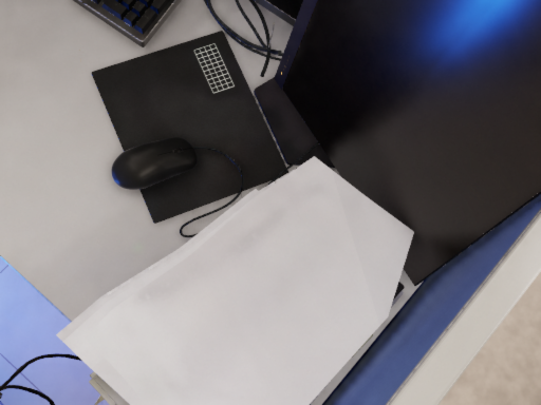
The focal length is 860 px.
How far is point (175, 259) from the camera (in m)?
1.069
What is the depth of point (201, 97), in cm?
125.2
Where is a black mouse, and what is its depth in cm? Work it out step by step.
Position in the image: (134, 167)
Endpoints: (113, 178), (192, 146)
Span in pixels = sqrt((192 - 113)^2 + (178 - 146)^2) = 85 px
True span ≈ 11.8 cm
Distance = focal length * true span / span in pixels = 860 * 11.8 / 85 = 119.4 cm
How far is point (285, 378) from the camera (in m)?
1.033
